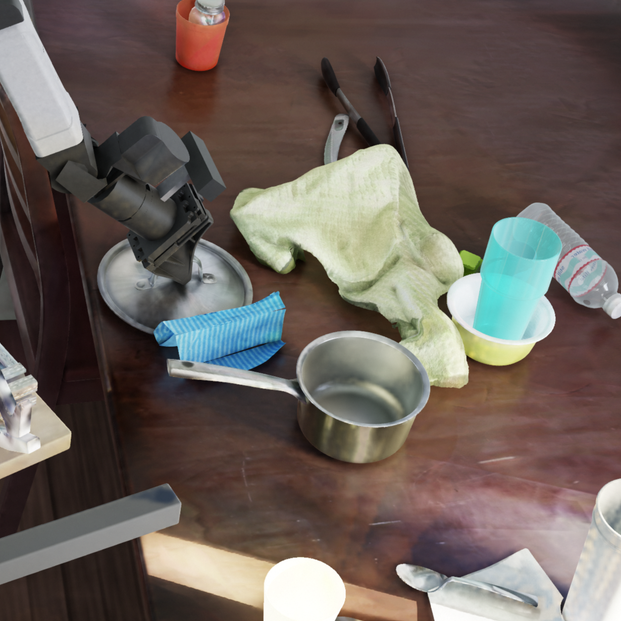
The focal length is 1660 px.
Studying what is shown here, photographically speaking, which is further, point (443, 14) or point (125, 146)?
point (443, 14)

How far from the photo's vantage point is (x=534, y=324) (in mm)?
2084

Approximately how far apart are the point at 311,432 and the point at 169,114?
2.119ft

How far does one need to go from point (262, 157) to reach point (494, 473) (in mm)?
616

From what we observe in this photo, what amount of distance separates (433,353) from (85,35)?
2.643 ft

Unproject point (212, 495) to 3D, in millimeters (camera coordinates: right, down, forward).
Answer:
(-108, 204, 1826)

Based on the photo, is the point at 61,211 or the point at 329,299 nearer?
the point at 329,299

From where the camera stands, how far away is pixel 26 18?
172.5 cm

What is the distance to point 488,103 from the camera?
2485mm

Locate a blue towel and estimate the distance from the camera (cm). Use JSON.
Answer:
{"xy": [252, 324], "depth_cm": 198.0}

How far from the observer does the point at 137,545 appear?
1762 millimetres

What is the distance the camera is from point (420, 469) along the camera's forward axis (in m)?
1.906

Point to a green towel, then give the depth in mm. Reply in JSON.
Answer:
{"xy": [358, 213], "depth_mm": 2154}

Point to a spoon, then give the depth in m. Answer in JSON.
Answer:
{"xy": [415, 580], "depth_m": 1.781}

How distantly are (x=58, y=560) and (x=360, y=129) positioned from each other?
1199 millimetres

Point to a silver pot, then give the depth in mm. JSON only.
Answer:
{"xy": [380, 383], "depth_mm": 1969}

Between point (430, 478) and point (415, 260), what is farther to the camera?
point (415, 260)

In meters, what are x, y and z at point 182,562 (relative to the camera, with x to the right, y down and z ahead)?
(-0.135, 0.266, 1.751)

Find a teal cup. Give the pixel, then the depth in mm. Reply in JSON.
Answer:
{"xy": [510, 299], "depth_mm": 1993}

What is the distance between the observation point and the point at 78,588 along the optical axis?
2642mm

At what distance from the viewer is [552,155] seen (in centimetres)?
241.2

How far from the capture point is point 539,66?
101.70 inches
